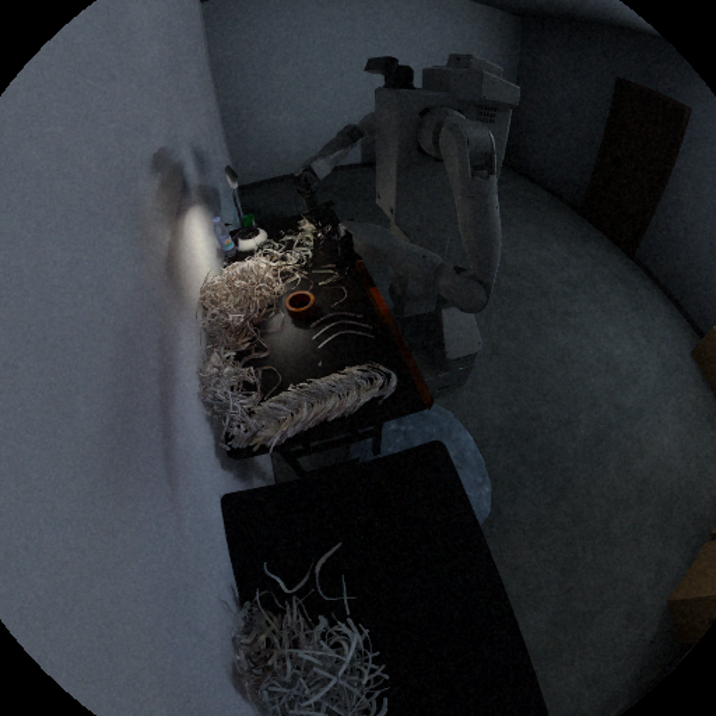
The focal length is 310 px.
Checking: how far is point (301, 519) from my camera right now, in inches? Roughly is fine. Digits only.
25
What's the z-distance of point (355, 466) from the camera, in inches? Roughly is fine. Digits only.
28
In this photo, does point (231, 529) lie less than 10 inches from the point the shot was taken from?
No
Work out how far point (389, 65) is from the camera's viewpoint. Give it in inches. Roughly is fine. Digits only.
20
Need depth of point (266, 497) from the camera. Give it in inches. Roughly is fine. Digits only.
26
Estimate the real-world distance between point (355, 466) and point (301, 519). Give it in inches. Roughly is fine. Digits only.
7
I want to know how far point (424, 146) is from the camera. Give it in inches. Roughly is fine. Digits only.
27
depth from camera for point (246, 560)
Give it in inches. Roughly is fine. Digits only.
22
